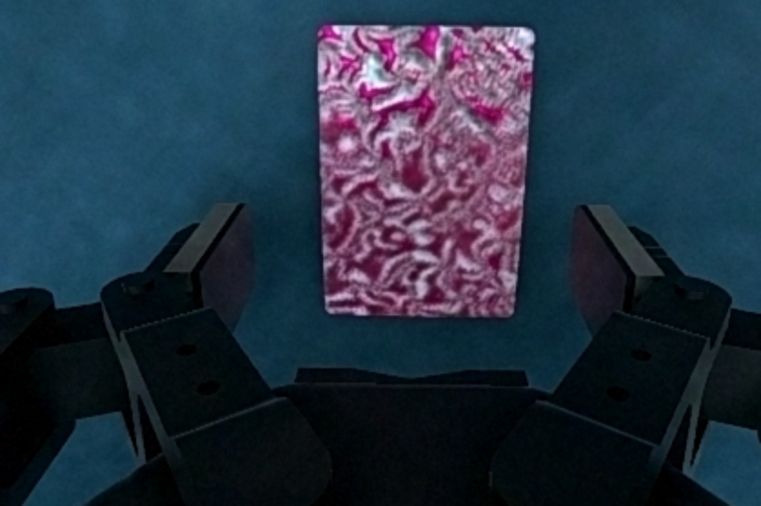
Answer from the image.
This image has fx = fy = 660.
**Question:** How far does the pink marbled card extend at its longest? Use a full sentence.
**Answer:** The physical length of the pink marbled card comes to roughly 84 millimetres.

**Question:** For a 80 millimetres opening, is the pink marbled card narrow enough?
**Answer:** yes

**Question:** What's the z-distance of the pink marbled card from the camera? Use a full sentence.
**Answer:** In camera coordinates, the pink marbled card has a depth of 178 millimetres.

